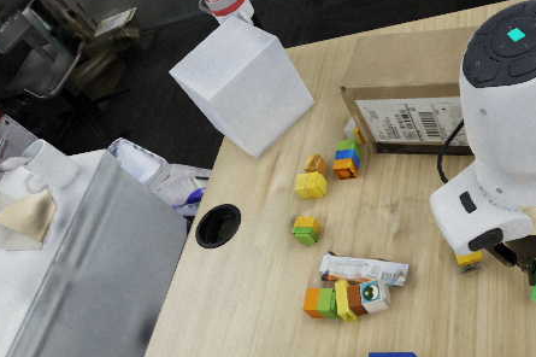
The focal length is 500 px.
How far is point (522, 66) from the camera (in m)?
0.301
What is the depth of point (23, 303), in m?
0.923
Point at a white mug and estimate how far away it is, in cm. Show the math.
Location: (63, 168)
Edge pixels: (29, 192), (58, 150)
Apparent size = √((58 - 29)² + (192 - 150)²) = 51 px
Real size ≈ 10.3 cm
Depth = focal length · real size / apparent size = 500 · 10.3 / 51 = 101.0 cm
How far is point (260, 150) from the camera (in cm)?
95.6
